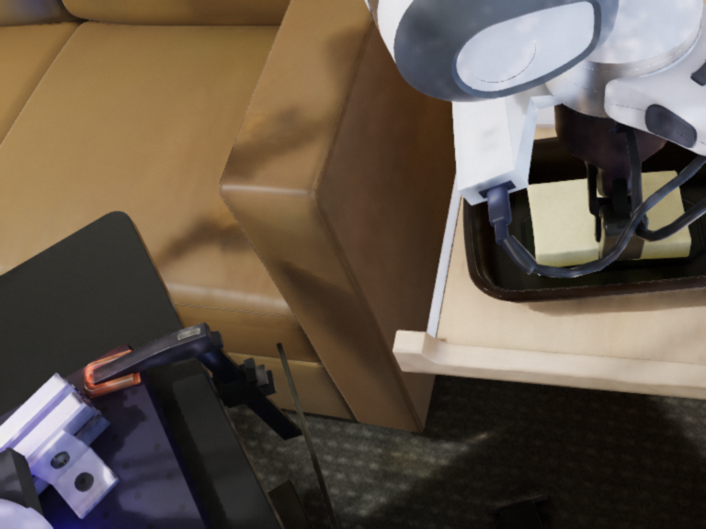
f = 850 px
Q1. What distance separates the point at 17,161 from the point at 316,437 in feet? Round it. Don't use digits.
A1. two feet

Q2. Give me the depth of the point at 307,37. Measure in feet. Round it. Don't use digits.
A2. three feet

Q3. For this image, determine the depth of the point at 370,420. Measure in feet. Round it. Don't use digits.
A3. four feet

Q4. Checking: how far is the point at 289,462 from my camera right now in feet? Round it. Don't use digits.
A4. five feet

Q5. Looking from the camera, how much further away is the point at 316,437 than the point at 289,167 in feet? Round it. Don't use digits.
A5. two feet

